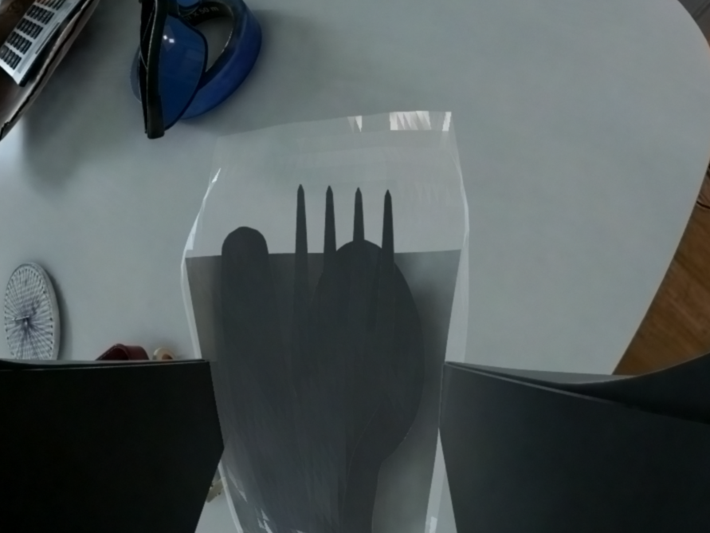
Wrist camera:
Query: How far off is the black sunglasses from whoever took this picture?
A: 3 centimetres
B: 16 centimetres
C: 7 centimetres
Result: B: 16 centimetres
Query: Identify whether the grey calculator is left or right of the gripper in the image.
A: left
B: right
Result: A: left
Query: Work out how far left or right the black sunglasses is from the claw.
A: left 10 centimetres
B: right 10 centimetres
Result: A: left 10 centimetres
